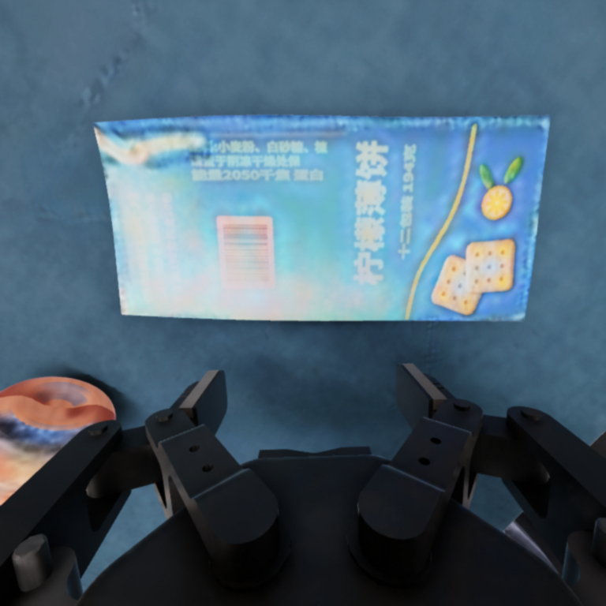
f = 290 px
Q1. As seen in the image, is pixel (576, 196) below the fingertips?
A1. no

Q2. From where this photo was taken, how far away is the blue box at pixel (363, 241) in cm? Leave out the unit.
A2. 14.8

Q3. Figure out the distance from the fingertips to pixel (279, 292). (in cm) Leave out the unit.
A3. 4.8

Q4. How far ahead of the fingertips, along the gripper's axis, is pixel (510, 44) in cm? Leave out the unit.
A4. 4.8

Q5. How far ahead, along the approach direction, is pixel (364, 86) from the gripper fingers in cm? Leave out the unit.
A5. 4.7

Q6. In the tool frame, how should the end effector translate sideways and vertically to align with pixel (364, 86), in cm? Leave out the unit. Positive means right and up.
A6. [3.1, 15.7]

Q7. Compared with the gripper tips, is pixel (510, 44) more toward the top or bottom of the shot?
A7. top

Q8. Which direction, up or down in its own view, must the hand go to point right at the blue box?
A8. up

